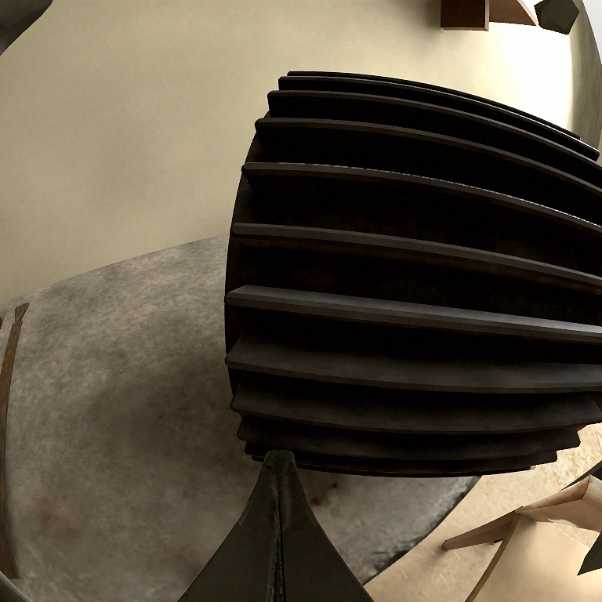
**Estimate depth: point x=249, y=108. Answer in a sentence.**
The z-distance from the camera to point x=249, y=108 is 18.7 inches.

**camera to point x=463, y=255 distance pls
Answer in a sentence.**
The camera sees point x=463, y=255 at a depth of 2.9 inches.

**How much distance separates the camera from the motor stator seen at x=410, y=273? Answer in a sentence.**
The range from the camera to the motor stator seen at x=410, y=273 is 3.6 inches.

